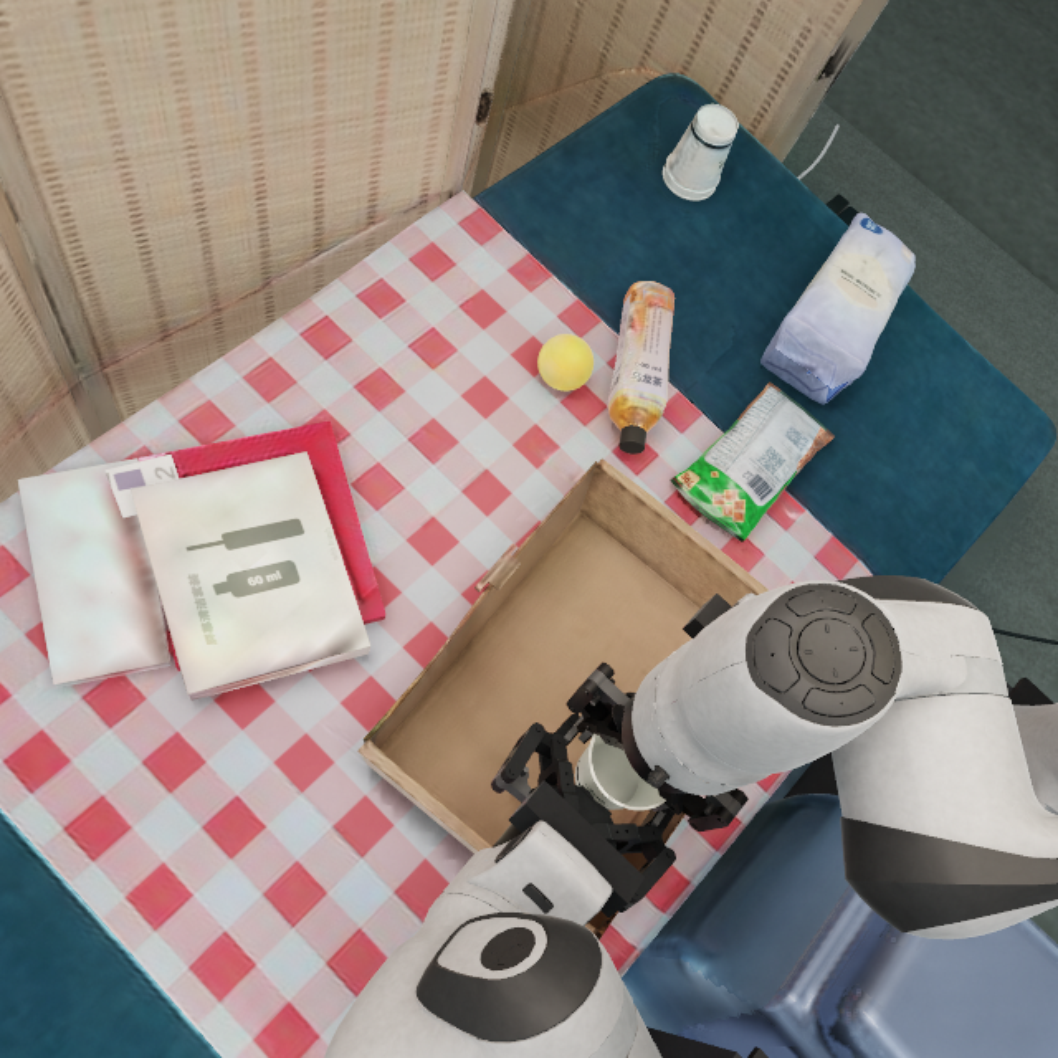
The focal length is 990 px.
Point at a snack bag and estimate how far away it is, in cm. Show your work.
Pixel: (752, 478)
Edges: (722, 434), (784, 488)
Size in pixels = √((784 − 722)² + (488 − 434)²) = 82 px
Actual size ≈ 9.2 cm
Distance = focal length × actual size / size in pixels = 990 × 9.2 / 82 = 111.1 cm
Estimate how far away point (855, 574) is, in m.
1.107
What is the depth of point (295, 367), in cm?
106.5
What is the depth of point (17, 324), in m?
1.094
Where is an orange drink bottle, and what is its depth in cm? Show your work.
Pixel: (632, 374)
Edges: (616, 354), (669, 358)
Size in pixels = √((669 − 616)² + (358 − 354)²) = 53 px
Actual size ≈ 5.9 cm
Distance = focal length × actual size / size in pixels = 990 × 5.9 / 53 = 110.2 cm
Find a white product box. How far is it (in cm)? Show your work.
Pixel: (266, 559)
Edges: (209, 472), (277, 677)
Size in pixels = √((277 − 209)² + (677 − 472)²) = 216 px
Actual size ≈ 21.3 cm
Distance = focal length × actual size / size in pixels = 990 × 21.3 / 216 = 97.6 cm
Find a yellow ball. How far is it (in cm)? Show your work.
Pixel: (556, 362)
Edges: (537, 362), (593, 362)
Size in pixels = 593 − 537 = 56 px
Actual size ≈ 6.1 cm
Distance = focal length × actual size / size in pixels = 990 × 6.1 / 56 = 107.8 cm
